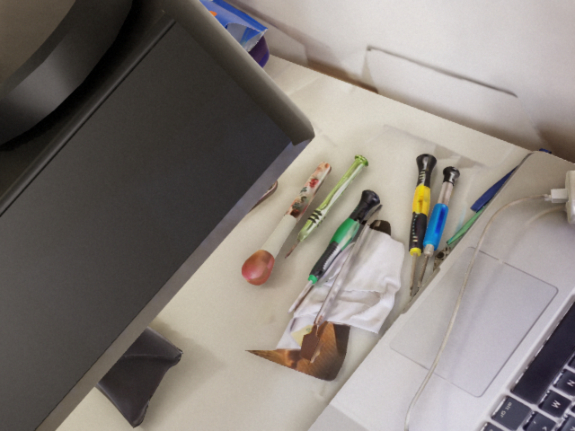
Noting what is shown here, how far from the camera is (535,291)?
26.24 inches

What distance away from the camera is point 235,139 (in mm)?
313

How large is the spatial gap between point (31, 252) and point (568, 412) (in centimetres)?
42.8

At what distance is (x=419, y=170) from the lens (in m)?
0.767

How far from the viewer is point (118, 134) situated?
0.292 meters

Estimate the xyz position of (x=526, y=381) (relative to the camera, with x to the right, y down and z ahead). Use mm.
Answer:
(163, 113, 624)

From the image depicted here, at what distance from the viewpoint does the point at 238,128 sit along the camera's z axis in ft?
1.024

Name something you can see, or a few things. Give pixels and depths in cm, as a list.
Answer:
- green screwdriver (312, 220): 76.0 cm
- white cloth (381, 268): 72.3 cm
- floral handle brush (252, 267): 72.6 cm
- brown printed card (324, 352): 68.8 cm

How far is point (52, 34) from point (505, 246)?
0.484m

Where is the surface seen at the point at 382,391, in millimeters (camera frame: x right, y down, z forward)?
(66, 123, 642)

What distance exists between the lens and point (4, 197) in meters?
0.285

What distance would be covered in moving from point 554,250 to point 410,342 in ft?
0.432

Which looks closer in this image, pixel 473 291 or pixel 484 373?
pixel 484 373

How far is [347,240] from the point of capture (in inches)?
28.97

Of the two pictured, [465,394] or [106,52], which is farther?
[465,394]

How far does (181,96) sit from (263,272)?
1.434ft

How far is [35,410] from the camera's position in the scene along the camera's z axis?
31.3 cm

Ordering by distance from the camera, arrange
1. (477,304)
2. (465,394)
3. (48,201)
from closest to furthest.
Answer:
(48,201), (465,394), (477,304)
